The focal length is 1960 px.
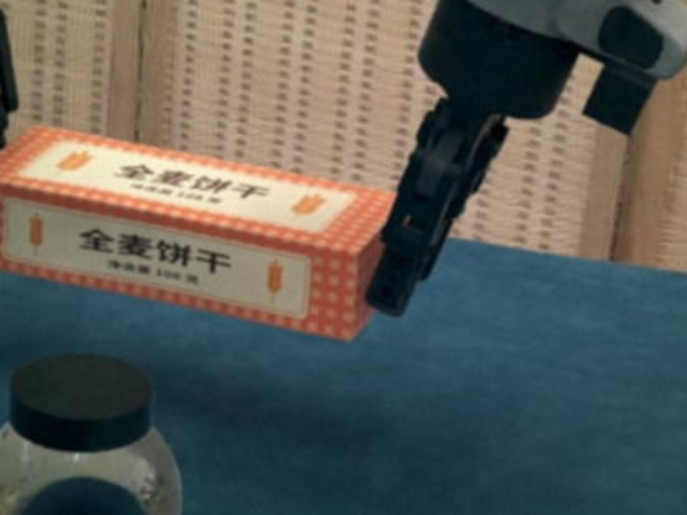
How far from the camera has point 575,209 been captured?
1676mm

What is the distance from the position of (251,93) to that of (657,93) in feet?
1.29

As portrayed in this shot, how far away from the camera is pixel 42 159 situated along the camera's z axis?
42.35 inches

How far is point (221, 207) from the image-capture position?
1026mm

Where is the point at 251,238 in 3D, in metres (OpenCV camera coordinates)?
(-0.047, -0.010, 1.005)

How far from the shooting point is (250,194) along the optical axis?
1047 millimetres

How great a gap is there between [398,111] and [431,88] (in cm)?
4.2

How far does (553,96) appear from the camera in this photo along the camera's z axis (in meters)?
0.97

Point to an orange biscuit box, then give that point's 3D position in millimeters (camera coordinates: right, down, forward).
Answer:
(145,219), at (-103, -20, 1022)

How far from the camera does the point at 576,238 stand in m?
1.68

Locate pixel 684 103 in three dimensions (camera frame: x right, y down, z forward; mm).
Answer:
(283, -128, 1624)

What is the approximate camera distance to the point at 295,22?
1761 mm

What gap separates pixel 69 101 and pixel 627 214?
22.43 inches

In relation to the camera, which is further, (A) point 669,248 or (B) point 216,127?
(B) point 216,127

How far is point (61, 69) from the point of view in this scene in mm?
1887

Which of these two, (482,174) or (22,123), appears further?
(22,123)

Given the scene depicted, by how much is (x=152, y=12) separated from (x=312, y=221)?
0.85 metres
